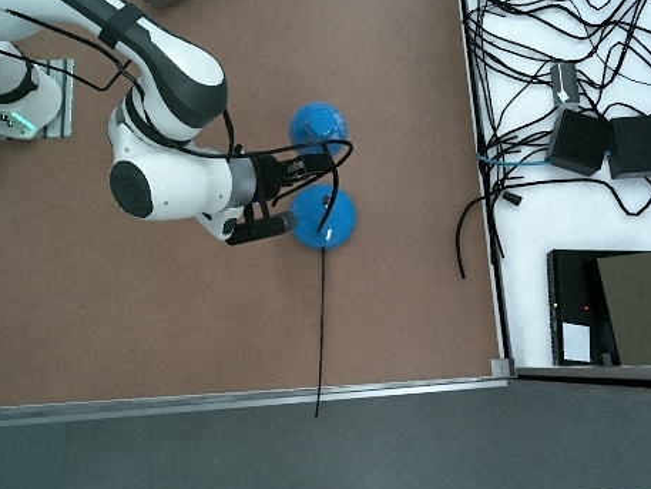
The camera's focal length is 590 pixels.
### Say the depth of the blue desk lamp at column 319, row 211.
~1.28 meters.

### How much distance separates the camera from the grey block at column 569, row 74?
~1.37 meters.

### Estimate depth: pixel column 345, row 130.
~1.08 meters.

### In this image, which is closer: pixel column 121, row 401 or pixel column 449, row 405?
Pixel column 121, row 401.

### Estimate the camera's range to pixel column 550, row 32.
~1.42 meters.

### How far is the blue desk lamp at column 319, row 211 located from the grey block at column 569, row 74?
~0.66 meters.

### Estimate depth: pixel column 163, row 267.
~1.29 meters.

